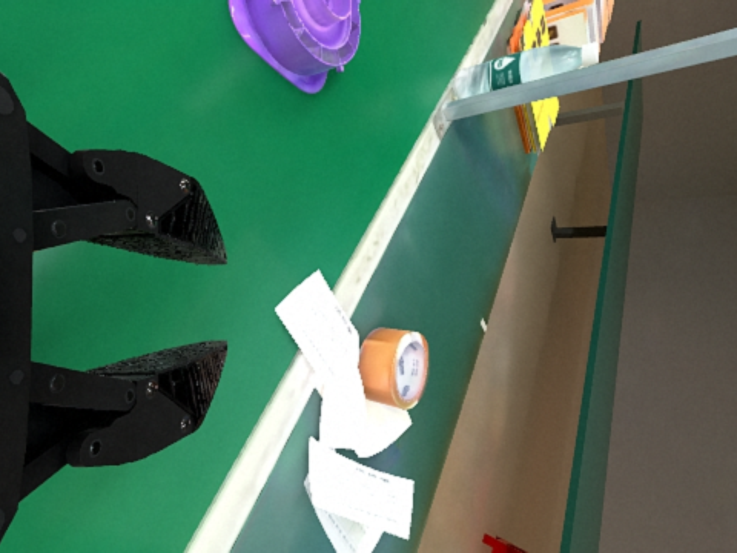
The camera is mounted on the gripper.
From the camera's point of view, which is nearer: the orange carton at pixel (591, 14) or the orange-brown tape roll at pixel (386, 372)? the orange-brown tape roll
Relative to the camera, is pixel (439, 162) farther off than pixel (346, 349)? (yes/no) yes
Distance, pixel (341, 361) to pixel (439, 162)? 40.5 centimetres
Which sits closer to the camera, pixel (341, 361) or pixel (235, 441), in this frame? pixel (235, 441)
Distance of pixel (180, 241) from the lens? 14.3 centimetres
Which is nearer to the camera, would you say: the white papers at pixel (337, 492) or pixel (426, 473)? the white papers at pixel (337, 492)
